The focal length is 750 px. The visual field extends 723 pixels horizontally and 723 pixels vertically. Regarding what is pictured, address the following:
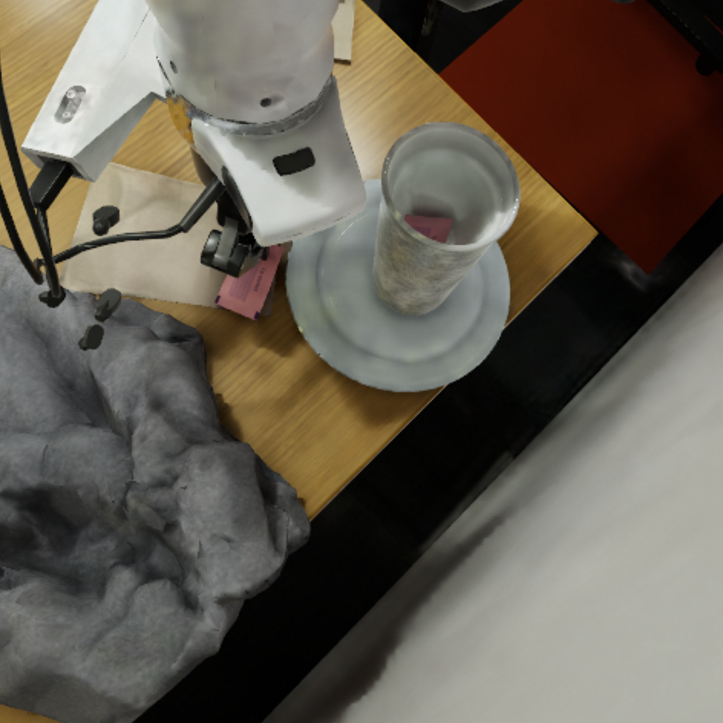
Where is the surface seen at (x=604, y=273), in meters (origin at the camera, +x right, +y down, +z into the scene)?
(0.506, -0.180, 1.553)

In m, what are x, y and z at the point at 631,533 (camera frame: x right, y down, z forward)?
(0.177, 0.112, 0.468)

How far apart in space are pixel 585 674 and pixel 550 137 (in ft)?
4.80

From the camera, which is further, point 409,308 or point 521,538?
point 521,538

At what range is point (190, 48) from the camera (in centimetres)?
34.4

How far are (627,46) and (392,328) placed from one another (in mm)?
1426

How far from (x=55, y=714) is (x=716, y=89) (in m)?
1.81

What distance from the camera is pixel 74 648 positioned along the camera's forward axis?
1.479 feet

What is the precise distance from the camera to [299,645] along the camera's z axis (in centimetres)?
125.9

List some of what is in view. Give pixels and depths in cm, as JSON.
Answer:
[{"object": "mottled cup", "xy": [480, 184], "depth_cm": 52.6}]

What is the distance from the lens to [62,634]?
1.487ft

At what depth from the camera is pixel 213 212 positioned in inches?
24.82

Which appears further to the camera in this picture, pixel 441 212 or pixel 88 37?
pixel 441 212

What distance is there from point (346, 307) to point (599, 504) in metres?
0.26

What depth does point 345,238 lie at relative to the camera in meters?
0.63

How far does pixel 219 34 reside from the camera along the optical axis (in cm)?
32.9

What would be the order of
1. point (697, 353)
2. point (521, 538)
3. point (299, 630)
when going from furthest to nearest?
point (299, 630), point (697, 353), point (521, 538)

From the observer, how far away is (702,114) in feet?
5.59
